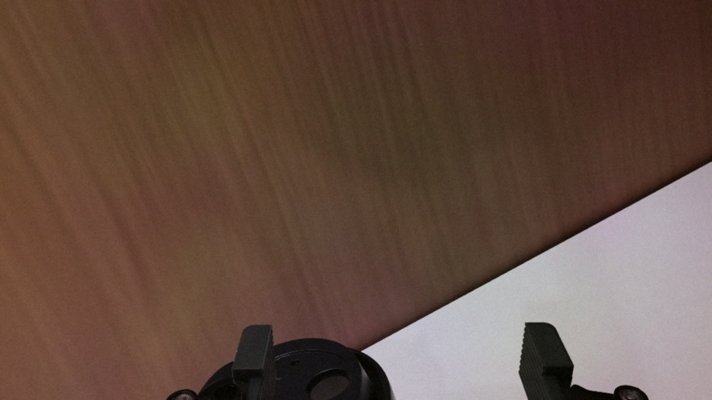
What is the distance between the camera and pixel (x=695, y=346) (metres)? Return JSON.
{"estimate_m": 0.346}
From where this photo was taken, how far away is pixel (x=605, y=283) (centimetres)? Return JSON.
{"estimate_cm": 42.3}
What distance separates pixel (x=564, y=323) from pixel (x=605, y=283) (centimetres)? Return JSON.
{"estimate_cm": 5.2}
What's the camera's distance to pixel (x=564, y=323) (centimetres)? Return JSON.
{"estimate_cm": 39.6}
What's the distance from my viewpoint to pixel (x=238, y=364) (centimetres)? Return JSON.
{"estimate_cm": 15.2}
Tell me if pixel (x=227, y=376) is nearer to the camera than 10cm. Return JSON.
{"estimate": false}
